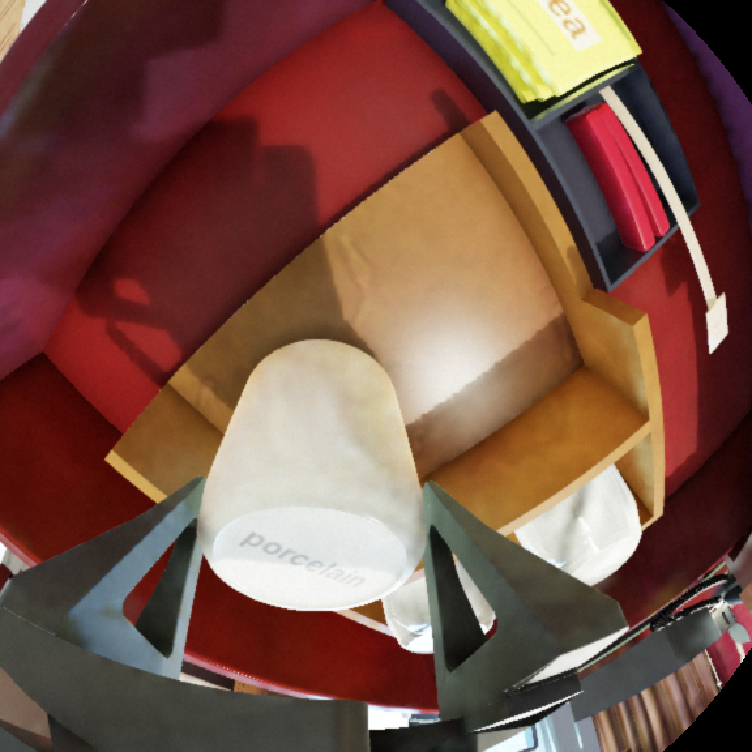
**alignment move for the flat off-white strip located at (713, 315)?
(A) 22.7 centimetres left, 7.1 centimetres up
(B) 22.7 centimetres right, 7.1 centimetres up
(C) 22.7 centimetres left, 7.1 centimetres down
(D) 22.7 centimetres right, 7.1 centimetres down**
(B)

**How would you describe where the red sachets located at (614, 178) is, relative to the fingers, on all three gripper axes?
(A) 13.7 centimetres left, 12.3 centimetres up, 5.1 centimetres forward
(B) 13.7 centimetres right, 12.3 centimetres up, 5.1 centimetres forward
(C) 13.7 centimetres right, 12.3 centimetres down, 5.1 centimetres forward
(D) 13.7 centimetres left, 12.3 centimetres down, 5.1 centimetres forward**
(B)

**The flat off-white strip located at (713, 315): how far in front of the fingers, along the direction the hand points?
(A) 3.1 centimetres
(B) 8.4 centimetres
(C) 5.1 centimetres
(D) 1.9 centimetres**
(A)

